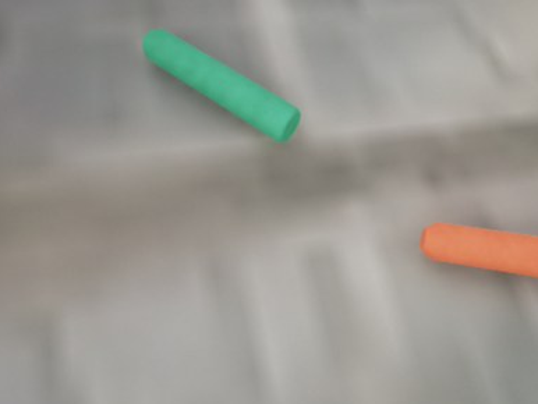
<question>I need the length of the green chalk at x=208, y=81. I need it in cm. Just the number.</question>
<answer>4.5</answer>
<question>Find the depth of the green chalk at x=208, y=81. I need it in cm. Just the number.</question>
<answer>15.4</answer>
